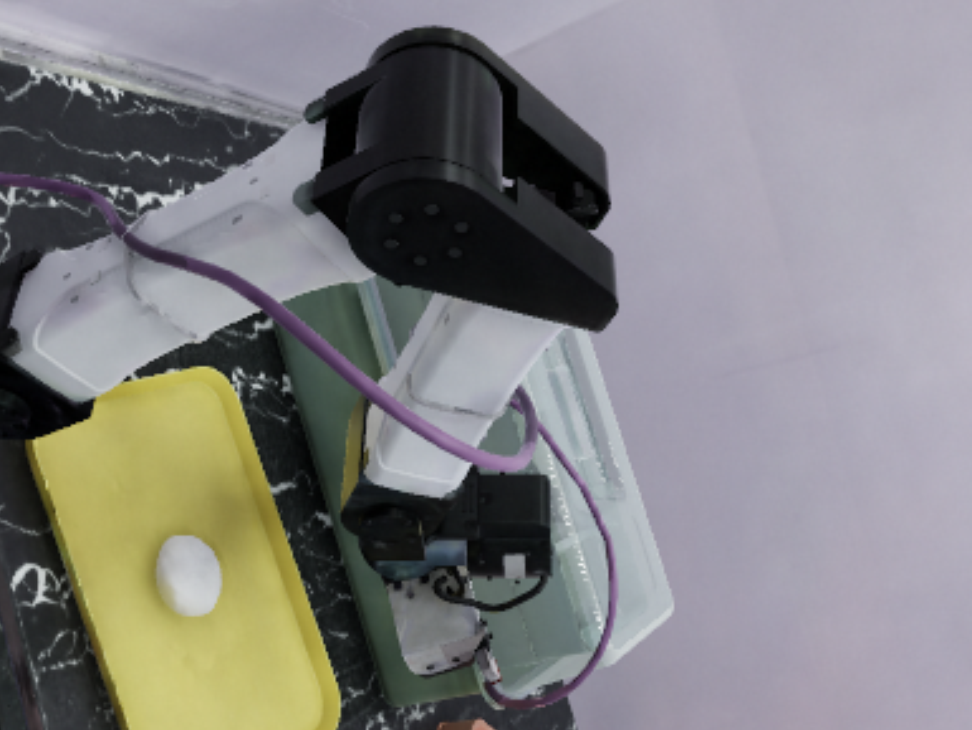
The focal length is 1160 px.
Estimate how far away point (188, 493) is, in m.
0.869
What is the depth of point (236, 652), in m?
0.861
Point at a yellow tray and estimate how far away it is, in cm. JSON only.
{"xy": [155, 458], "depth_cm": 85.1}
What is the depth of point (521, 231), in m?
0.453
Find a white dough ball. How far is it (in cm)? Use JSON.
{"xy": [175, 569], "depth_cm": 80.5}
